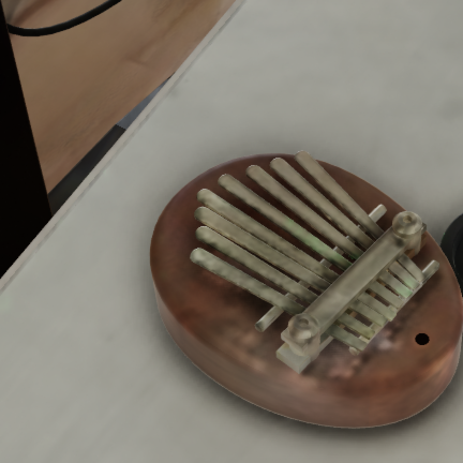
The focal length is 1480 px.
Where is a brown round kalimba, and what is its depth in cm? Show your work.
Position in the image: (312, 265)
Edges: (158, 216), (457, 366)
Apparent span = sqrt((457 - 158)**2 + (366 - 216)**2) = 335 px
Real span ~ 7.2 cm
Depth = focal length * real span / apparent span = 1480 * 7.2 / 335 = 31.8 cm
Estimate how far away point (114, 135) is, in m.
0.996
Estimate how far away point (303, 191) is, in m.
0.312
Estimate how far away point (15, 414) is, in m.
0.308
